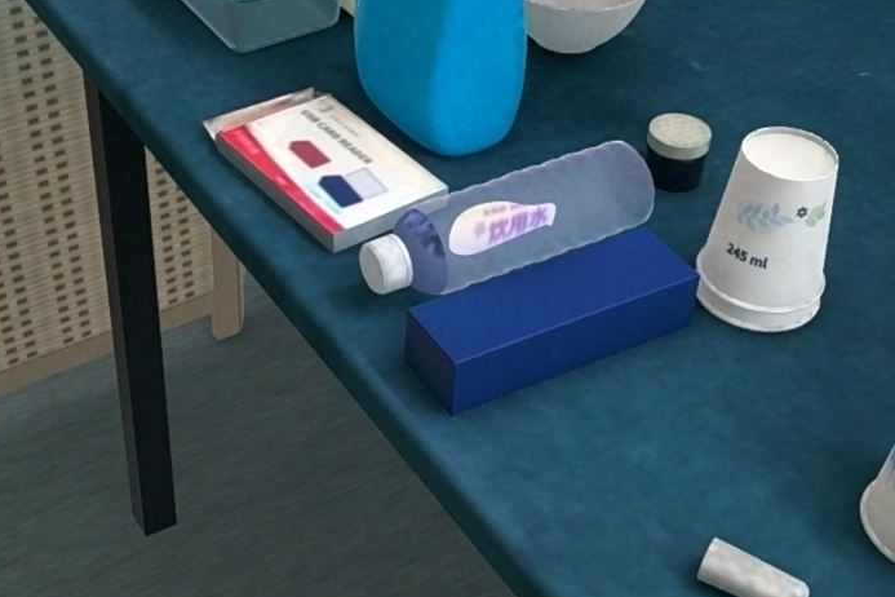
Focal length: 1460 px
Pick the nearer of the nested paper cup located at column 757, row 269 and the clear rectangular container located at column 251, row 29.
It looks like the nested paper cup is nearer.

Check the length of the nested paper cup located at column 757, row 269. A rough figure will do.
11 centimetres end to end.

teleop here, will the nested paper cup located at column 757, row 269 fit between the pads at 4 centimetres open? Write 1 for yes and 0 for no.
0

How wide is the dark blue box located at column 451, row 337 from the gripper's point of view? A rough figure will do.
roughly 6 centimetres

What length does the dark blue box located at column 451, row 337 have? A rough figure will do.
It comes to about 17 centimetres.

